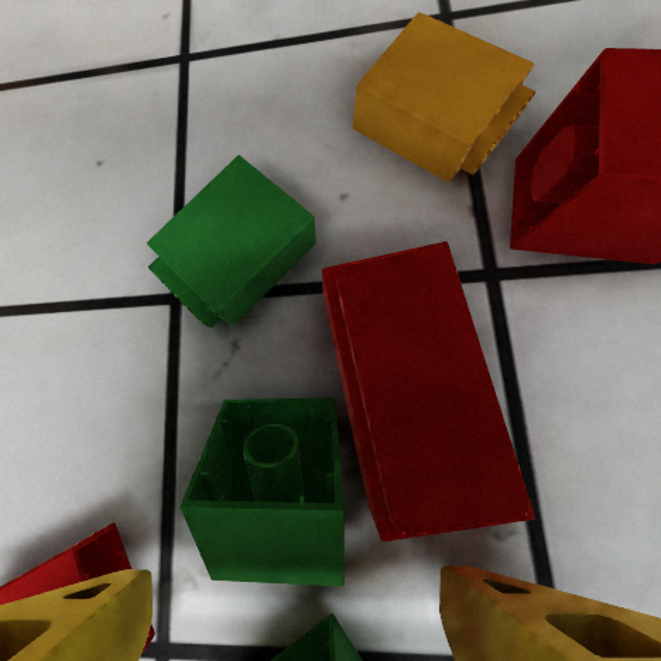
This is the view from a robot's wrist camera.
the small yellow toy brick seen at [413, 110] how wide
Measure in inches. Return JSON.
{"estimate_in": 1.7}
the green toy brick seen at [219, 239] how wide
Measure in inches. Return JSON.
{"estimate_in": 1.7}
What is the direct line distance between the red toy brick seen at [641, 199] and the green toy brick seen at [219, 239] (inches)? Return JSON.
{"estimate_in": 3.8}
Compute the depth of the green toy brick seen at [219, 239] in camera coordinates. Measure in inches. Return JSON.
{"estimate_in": 3.3}
